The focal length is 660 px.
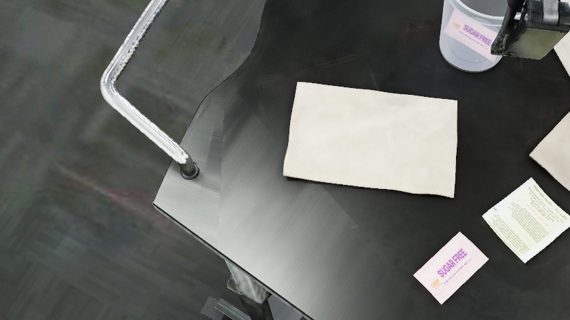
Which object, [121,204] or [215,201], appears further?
[121,204]

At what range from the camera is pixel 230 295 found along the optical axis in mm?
1589

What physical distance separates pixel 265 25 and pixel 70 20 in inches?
55.13

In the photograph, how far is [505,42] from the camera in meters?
0.470

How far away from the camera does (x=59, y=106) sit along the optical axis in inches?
71.72

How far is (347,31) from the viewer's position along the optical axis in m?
0.704

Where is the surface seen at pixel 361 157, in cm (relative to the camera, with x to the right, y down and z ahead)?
(7.5, -0.2, 64.3)

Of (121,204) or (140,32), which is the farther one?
(121,204)

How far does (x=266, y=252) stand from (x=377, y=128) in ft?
0.544

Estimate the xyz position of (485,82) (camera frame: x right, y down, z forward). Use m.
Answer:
(0.205, -0.080, 0.671)

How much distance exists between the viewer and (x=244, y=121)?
0.667 metres

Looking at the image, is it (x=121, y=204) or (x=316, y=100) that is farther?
(x=121, y=204)

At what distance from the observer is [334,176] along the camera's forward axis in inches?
25.00

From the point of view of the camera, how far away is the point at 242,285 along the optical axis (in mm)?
850

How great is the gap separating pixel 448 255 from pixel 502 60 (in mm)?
220

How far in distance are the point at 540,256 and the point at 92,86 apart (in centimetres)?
149.6

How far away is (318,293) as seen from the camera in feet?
1.953
